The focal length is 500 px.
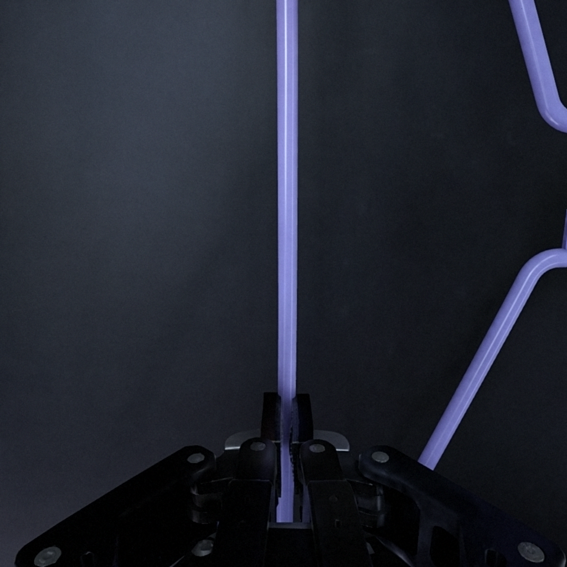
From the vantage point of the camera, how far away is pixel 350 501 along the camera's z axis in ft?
0.417

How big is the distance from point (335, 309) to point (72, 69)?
18.0 cm

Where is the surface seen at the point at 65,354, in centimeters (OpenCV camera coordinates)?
(-12.5, 4.0, 28.5)

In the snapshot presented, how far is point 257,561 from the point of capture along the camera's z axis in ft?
0.356

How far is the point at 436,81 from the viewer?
0.240m

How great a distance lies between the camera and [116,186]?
0.257 m

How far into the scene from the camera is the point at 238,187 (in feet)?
0.841

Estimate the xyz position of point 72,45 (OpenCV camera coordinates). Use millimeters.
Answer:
(-101, -114, 238)

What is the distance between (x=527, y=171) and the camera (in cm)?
25.1

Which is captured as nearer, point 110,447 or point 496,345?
point 496,345

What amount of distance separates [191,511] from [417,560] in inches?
2.67

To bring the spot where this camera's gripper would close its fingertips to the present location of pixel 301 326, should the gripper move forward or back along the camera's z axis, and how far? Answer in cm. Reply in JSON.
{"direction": "forward", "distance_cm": 7.3}

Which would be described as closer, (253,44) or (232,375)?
(253,44)

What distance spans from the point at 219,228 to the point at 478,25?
0.520ft

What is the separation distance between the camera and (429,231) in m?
0.261

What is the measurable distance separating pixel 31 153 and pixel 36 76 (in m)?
0.037

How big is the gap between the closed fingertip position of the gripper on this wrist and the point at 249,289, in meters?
0.086

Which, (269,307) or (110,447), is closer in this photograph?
(269,307)

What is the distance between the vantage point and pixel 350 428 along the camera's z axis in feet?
0.968

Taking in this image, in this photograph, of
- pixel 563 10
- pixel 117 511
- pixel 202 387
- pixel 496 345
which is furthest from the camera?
pixel 202 387

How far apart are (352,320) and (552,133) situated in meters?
0.137

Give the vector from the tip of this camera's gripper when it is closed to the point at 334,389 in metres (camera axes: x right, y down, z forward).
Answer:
(0.028, 0.007, 0.083)

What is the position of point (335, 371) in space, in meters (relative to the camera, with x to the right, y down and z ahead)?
(0.030, 0.051, 0.285)

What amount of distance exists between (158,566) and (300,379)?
154 millimetres

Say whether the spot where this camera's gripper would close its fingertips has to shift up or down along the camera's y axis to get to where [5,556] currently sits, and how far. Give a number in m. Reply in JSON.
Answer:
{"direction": "down", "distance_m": 0.125}

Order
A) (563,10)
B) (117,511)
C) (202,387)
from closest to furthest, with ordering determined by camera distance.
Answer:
(117,511)
(563,10)
(202,387)

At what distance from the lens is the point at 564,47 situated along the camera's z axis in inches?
9.26
